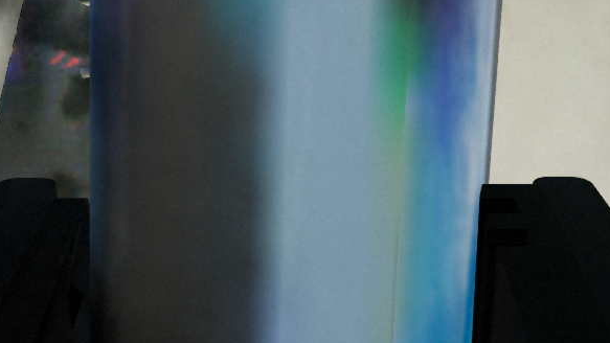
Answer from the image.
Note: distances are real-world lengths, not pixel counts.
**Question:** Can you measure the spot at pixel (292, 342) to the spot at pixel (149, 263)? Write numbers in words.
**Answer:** Nine millimetres

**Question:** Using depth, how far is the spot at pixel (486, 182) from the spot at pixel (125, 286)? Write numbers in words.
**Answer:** Twenty-five millimetres

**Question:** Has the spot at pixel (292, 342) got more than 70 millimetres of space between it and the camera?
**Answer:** No

